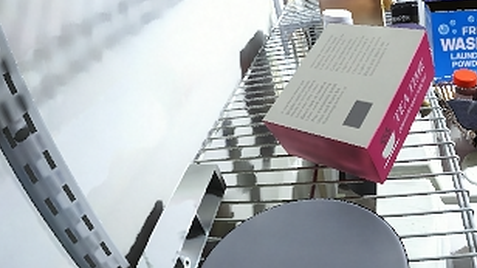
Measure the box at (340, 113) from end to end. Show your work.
Real span: about 16.1 cm
Edges: (318, 163), (381, 26)
Span in pixels = sqrt((381 - 318)^2 + (163 - 26)^2) = 151 px
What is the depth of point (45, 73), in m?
0.264
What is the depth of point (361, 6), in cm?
63.4
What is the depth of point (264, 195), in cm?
79.4
